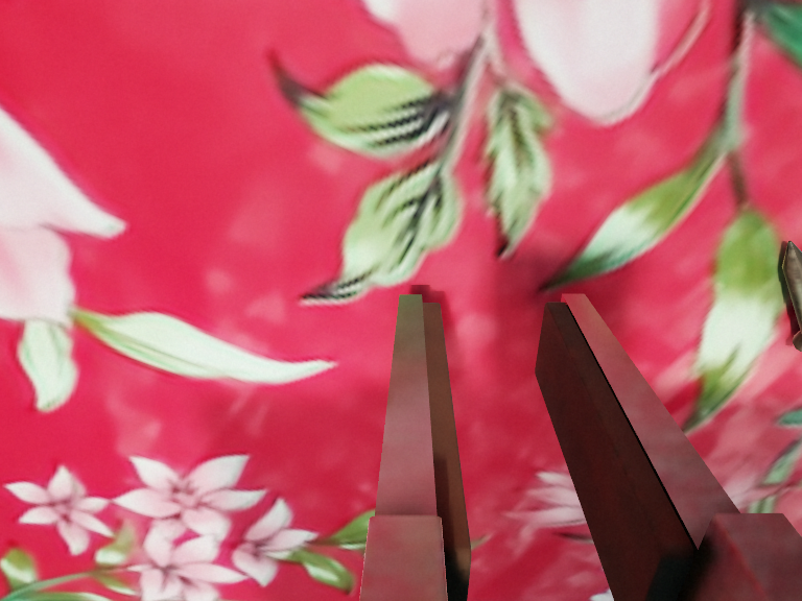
Using the gripper's own axes, the move from the fingertips to pixel 787,254 is 2.2 inches right, 0.4 inches up and 0.5 inches forward.
